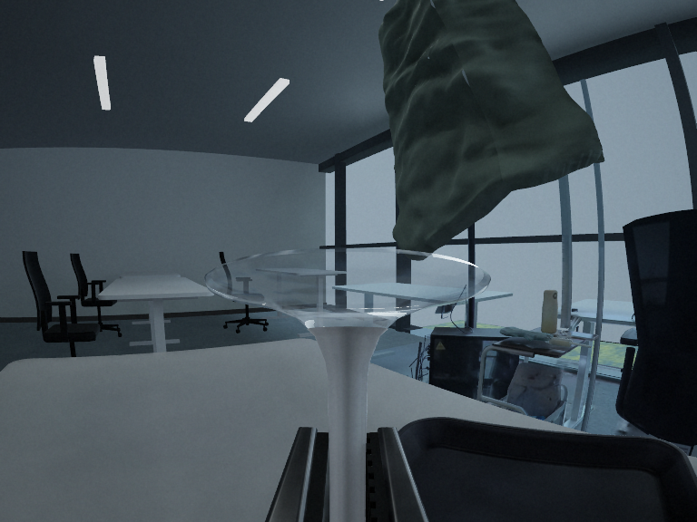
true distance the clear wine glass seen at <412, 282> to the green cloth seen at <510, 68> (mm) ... 194
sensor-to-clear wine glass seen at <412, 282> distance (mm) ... 62
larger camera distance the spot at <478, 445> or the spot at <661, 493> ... spot at <478, 445>
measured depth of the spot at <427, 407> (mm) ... 461
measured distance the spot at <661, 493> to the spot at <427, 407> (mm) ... 324
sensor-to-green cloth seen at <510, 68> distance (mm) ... 185
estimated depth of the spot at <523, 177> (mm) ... 168
